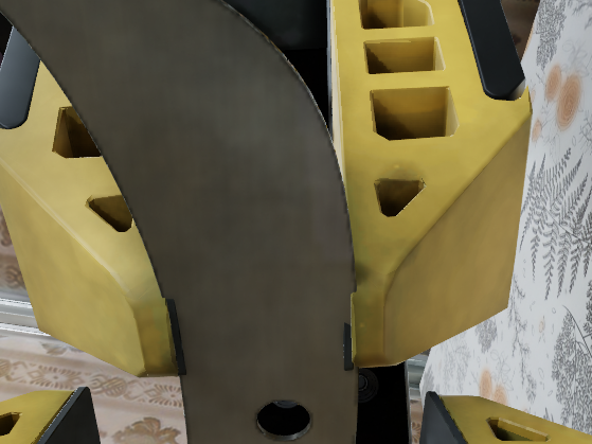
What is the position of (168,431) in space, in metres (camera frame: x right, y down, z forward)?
(-0.137, 0.226, 0.755)

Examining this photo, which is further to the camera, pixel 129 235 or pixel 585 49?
pixel 585 49

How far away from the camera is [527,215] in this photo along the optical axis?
0.55 meters

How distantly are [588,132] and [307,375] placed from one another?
0.43 m

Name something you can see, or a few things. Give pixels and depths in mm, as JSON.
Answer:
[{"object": "grey oval ring", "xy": [230, 167], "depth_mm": 68}]

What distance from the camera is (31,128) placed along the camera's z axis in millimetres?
92

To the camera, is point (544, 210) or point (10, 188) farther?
point (544, 210)

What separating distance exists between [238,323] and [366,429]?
0.10m

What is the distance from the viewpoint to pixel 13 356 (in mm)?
813

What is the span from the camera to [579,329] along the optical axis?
0.43 m

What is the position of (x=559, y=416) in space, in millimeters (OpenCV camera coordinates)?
(163, 121, 437)

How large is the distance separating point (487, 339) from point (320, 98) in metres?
0.49

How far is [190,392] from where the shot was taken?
0.08 metres

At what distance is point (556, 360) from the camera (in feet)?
1.49

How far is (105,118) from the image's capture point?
66 millimetres

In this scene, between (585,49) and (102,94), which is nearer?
(102,94)

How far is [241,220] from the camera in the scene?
0.07 m
